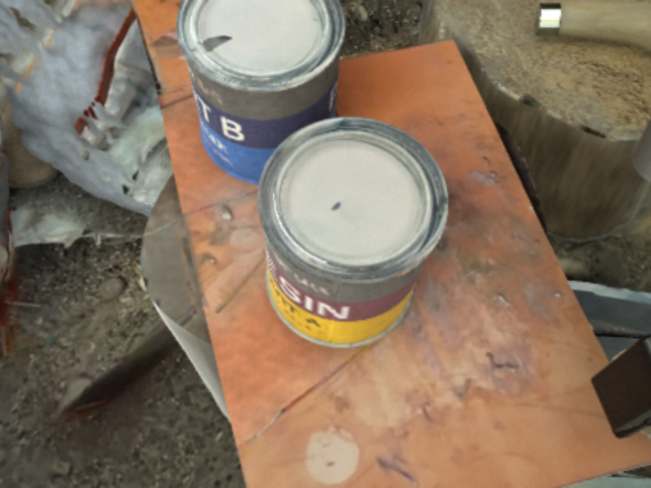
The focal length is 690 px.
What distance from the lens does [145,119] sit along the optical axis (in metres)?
0.696

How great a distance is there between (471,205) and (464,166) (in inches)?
1.21

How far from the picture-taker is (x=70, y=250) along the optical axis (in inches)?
31.82

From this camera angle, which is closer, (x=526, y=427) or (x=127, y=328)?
(x=526, y=427)

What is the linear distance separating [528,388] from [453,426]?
0.055 m

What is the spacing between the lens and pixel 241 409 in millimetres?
425

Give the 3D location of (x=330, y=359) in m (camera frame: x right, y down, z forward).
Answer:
(0.003, 0.073, 0.442)

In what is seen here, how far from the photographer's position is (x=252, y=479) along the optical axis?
409 mm

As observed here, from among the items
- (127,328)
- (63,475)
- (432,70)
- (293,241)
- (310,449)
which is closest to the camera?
(293,241)

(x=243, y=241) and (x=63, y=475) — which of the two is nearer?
(x=243, y=241)

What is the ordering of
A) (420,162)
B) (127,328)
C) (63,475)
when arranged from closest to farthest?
(420,162) < (63,475) < (127,328)

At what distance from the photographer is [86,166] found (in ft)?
2.457

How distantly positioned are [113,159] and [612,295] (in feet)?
1.775

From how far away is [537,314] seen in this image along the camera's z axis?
463 mm

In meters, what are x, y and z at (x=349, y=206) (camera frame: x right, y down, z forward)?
(0.013, -0.019, 0.360)

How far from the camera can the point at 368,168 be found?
0.370 meters

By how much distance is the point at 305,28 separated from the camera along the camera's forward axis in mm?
410

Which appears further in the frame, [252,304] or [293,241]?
[252,304]

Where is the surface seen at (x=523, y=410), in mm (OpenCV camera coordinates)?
(123, 104, 434)

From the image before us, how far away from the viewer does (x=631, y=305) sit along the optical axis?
2.385ft

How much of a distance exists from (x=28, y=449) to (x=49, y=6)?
1.436ft

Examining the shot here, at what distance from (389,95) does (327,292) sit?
0.726ft

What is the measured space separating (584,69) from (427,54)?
0.689ft
